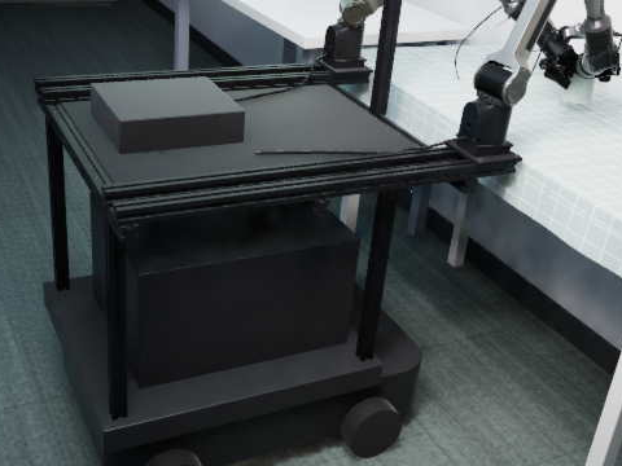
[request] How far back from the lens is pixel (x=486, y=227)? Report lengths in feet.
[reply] 9.2 feet.
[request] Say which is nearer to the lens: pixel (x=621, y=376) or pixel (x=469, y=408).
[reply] Pixel (x=621, y=376).
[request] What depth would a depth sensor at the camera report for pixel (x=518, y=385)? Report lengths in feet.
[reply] 7.6 feet.
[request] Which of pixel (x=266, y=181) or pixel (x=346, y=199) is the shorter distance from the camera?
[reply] Pixel (x=266, y=181).
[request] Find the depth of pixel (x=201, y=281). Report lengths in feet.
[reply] 5.6 feet.
